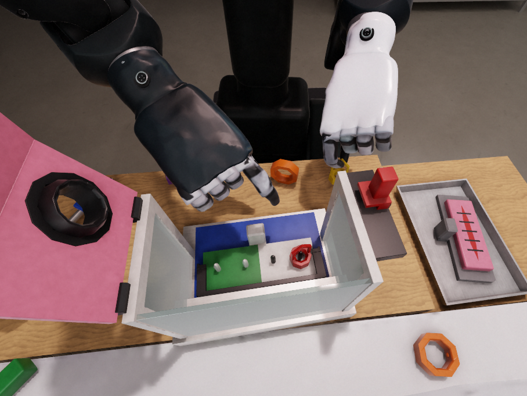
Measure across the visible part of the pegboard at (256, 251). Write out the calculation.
Physical size: about 7.0 cm
Opposite edges: (253, 224), (261, 282)
Size in pixels = sqrt((261 - 253)^2 + (282 - 224)^2) = 59 px
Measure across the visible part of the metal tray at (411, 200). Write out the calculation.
Physical size: about 19.0 cm
Opposite edges: (440, 181), (488, 299)
Size in pixels = sqrt((488 - 440)^2 + (299 - 181)^2) = 127 px
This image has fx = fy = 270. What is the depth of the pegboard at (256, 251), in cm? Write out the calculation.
Distance = focal length * physical size / size in pixels = 270 * 7.0 / 59 = 32.0 cm
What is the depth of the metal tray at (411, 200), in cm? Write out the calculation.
Distance = focal length * physical size / size in pixels = 270 * 19.0 / 127 = 40.4 cm
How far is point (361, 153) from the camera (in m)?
0.32
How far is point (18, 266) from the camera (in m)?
0.14
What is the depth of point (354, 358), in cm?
29.8
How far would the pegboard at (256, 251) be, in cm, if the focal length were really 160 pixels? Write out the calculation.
Distance = focal length * physical size / size in pixels = 160 * 7.0 / 59 = 19.0 cm
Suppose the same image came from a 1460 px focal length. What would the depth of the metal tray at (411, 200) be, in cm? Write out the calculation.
Distance = focal length * physical size / size in pixels = 1460 * 19.0 / 127 = 218.4 cm
